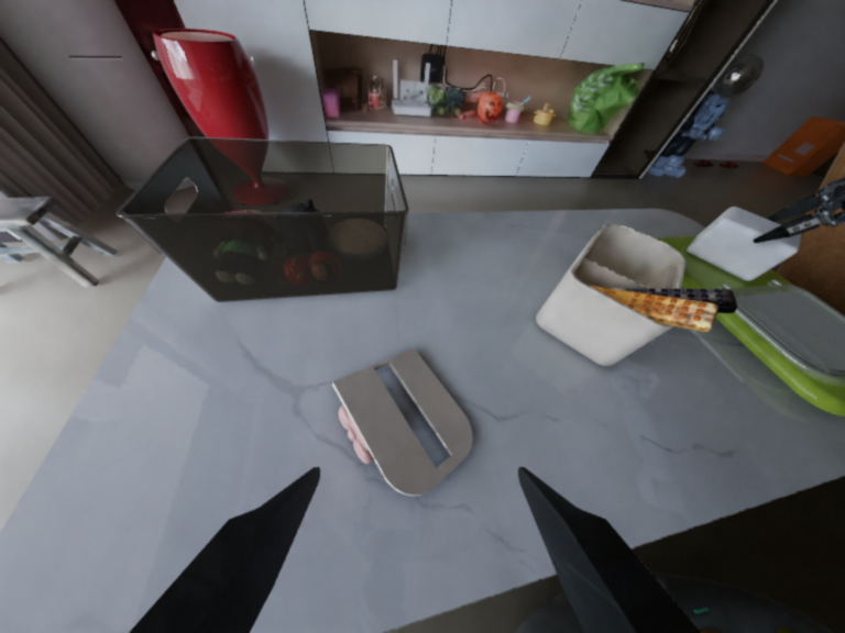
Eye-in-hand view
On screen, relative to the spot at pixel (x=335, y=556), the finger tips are higher.
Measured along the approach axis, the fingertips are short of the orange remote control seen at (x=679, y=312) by 0.161 m.
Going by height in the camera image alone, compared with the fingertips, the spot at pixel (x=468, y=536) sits lower.
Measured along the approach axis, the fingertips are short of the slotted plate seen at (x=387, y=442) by 0.128 m.
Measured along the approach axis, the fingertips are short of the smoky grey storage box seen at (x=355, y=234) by 0.197 m.
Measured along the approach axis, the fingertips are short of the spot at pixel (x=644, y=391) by 0.225 m.
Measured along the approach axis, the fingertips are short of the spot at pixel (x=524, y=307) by 0.305 m.
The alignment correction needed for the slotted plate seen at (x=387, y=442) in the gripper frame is 0.032 m to the left and 0.065 m down.
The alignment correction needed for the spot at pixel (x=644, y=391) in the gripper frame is 0.304 m to the right and 0.051 m down.
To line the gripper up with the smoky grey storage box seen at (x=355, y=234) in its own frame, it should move 0.079 m to the left and 0.153 m up.
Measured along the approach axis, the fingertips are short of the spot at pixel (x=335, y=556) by 0.095 m.
